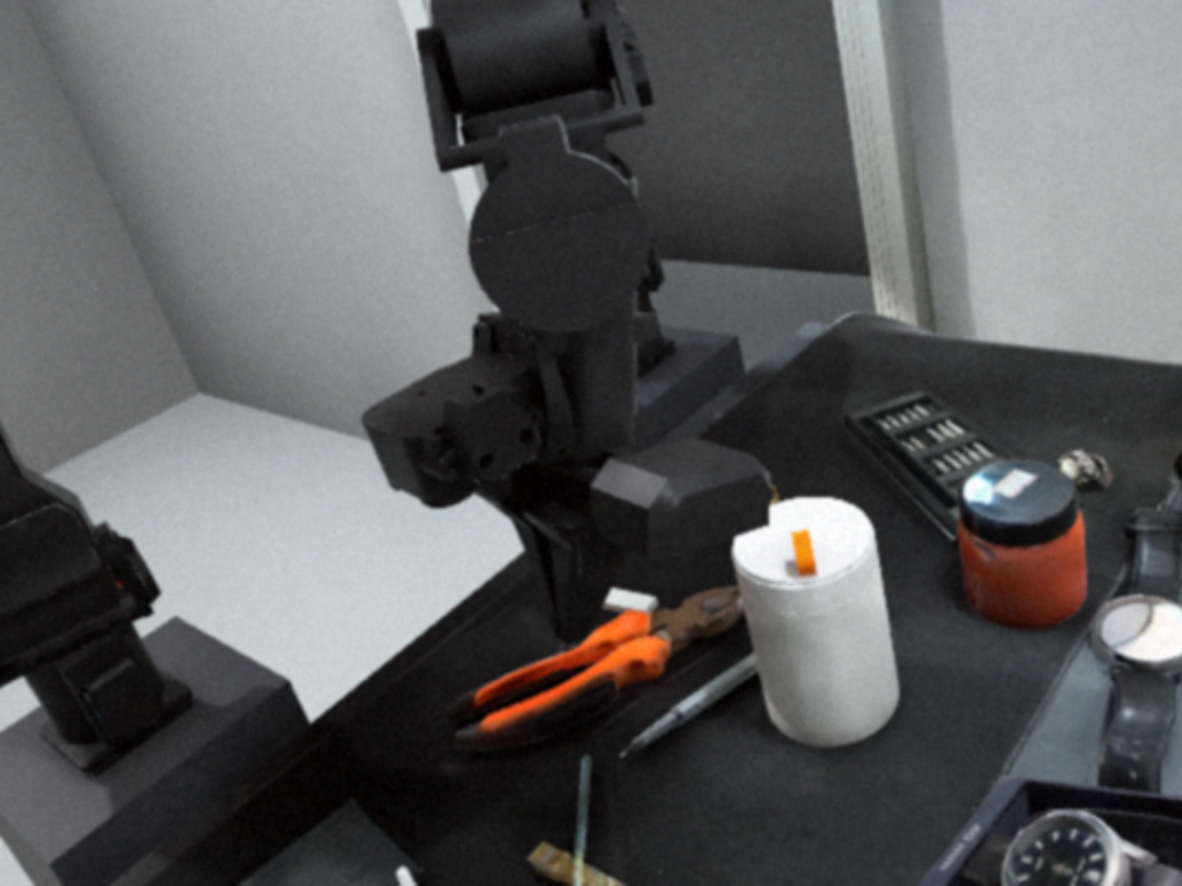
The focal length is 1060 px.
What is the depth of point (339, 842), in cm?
49.4
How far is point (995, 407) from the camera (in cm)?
72.7
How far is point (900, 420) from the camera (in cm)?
72.2
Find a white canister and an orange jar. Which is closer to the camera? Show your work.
White canister: pixel (831, 650), depth ≈ 46.3 cm
Orange jar: pixel (1004, 575), depth ≈ 51.7 cm
Comparison: 46.3 < 51.7
Answer: white canister
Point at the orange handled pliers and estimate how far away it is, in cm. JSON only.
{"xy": [657, 635], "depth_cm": 56.5}
